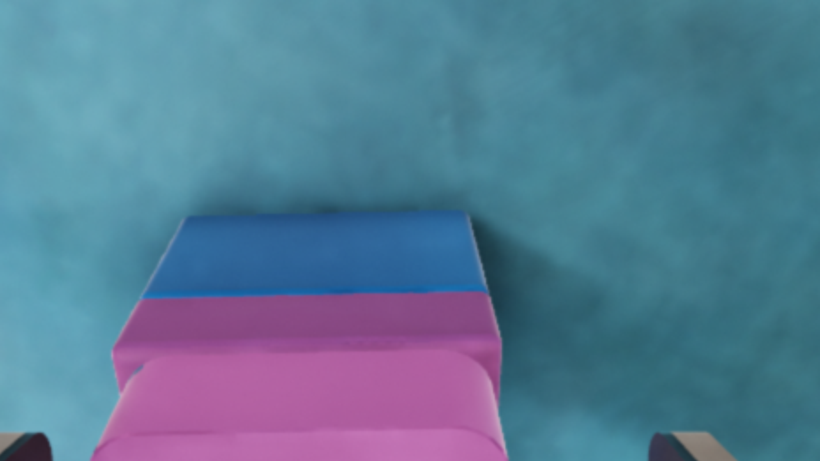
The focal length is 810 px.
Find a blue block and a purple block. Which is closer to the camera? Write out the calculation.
Blue block: at (311, 253), depth ~ 16.4 cm
Purple block: at (338, 456), depth ~ 11.8 cm
Compare the depths: 11.8 < 16.4
Closer: purple block
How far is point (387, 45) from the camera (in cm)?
16.6
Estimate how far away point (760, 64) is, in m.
0.169
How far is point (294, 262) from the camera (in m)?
0.161
